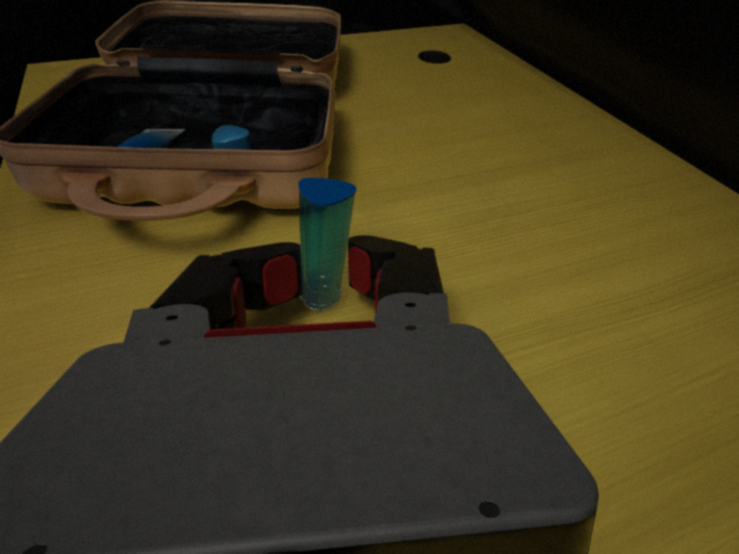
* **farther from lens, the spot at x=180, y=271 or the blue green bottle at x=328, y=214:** spot at x=180, y=271
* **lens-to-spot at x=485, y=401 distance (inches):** 6.5
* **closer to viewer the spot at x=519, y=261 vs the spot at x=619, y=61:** spot at x=519, y=261
